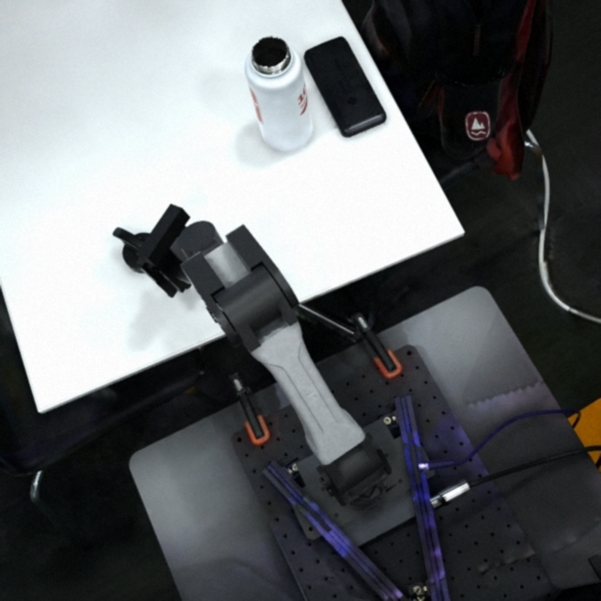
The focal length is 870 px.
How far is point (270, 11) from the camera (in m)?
1.641
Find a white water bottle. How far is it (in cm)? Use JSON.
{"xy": [286, 120], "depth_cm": 143.8}
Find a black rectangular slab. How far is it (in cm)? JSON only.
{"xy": [349, 82], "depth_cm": 154.7}
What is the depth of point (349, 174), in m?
1.508
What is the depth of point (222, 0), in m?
1.661
